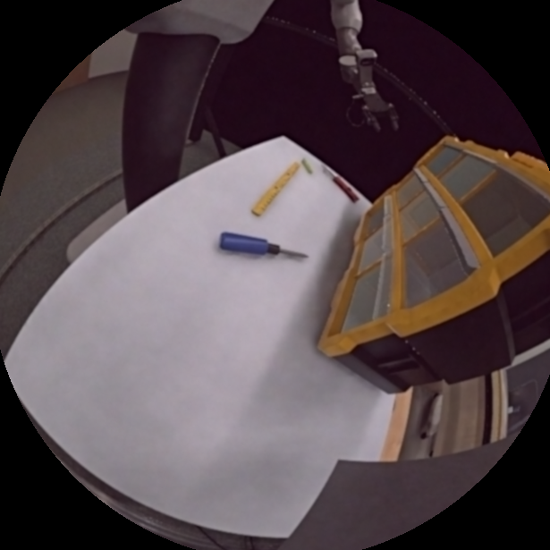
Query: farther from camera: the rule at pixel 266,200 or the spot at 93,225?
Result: the spot at 93,225
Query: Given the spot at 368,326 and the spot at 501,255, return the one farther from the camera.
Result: the spot at 368,326
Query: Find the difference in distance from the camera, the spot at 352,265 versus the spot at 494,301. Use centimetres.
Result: about 24.6 cm
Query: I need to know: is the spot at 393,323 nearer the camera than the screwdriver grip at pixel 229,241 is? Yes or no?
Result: yes
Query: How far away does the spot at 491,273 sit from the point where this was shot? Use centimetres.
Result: about 7.3 cm
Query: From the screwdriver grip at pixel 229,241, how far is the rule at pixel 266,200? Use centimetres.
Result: about 12.5 cm
